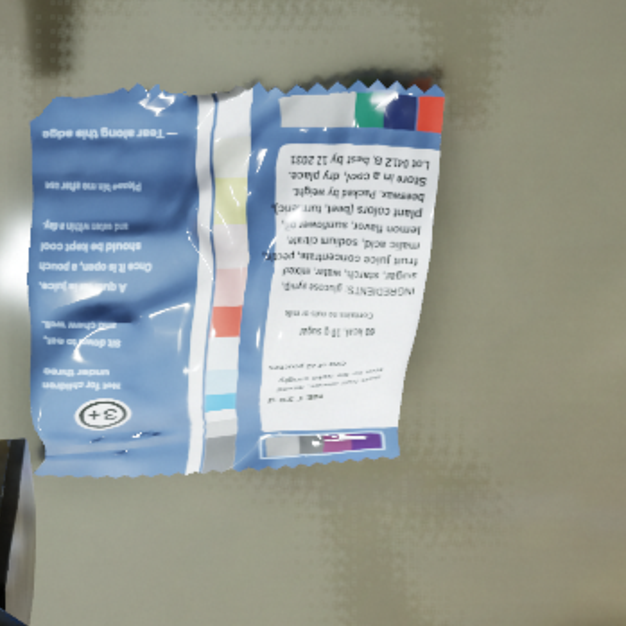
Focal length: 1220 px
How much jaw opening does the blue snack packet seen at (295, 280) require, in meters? 0.065 m
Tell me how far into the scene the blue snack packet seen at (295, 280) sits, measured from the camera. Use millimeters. 201 mm
